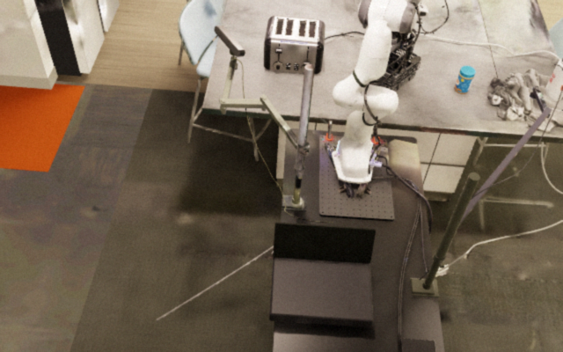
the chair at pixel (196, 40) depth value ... 11.8ft
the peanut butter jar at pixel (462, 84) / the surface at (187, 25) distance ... 5.2ft
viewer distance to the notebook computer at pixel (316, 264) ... 7.3ft
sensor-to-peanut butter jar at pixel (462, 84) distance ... 9.8ft
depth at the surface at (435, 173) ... 11.9ft
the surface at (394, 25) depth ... 7.3ft
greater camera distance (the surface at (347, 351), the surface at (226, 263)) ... The surface at (226, 263)
